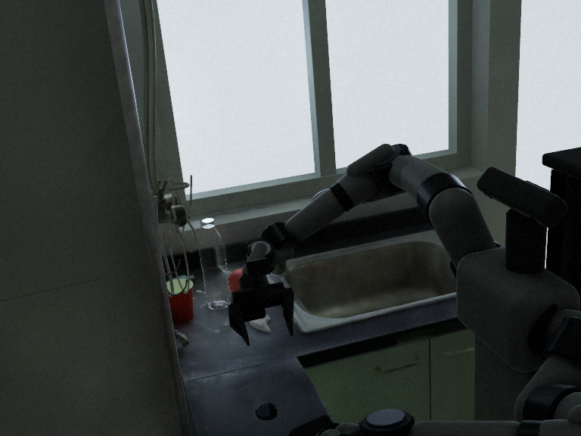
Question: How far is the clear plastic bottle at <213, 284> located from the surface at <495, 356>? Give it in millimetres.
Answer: about 717 mm

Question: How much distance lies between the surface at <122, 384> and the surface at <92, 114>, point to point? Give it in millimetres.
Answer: about 389 mm

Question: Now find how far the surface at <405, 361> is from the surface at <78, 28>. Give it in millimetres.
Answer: about 1036 mm

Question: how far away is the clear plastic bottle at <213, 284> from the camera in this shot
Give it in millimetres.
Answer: about 1617 mm

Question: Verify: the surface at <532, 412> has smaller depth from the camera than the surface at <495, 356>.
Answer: yes

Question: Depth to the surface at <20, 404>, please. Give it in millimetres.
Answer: about 945 mm

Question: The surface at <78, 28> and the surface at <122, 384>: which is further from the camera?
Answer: the surface at <122, 384>

